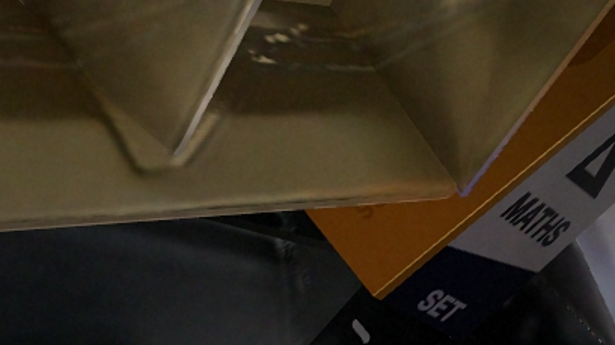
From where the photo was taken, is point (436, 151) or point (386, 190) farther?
point (436, 151)

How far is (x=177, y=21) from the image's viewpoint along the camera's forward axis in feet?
0.842

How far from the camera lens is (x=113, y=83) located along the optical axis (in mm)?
272

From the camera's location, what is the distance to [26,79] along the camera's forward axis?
26.6 centimetres

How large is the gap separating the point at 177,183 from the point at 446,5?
0.297 feet

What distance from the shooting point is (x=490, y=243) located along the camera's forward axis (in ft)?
1.323

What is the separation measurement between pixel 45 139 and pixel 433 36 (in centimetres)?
10.6

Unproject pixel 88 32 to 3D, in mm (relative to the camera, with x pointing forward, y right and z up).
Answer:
(274, -47, 30)

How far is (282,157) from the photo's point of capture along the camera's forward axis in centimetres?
28.0

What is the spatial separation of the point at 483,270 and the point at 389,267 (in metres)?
0.041

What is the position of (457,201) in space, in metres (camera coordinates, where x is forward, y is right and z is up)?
(0.387, 0.047, -0.009)

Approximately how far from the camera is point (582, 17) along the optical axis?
27.9 centimetres

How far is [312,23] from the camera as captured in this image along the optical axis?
0.349 m

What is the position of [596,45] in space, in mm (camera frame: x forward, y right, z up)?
(383, 90, 39)

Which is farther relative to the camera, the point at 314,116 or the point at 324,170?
the point at 314,116

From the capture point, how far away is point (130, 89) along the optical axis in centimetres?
26.9

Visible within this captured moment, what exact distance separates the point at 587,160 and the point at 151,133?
0.177 metres

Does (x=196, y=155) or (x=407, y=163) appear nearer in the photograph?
(x=196, y=155)

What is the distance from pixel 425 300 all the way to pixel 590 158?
0.071 m

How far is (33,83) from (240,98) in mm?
51

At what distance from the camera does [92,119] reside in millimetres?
264
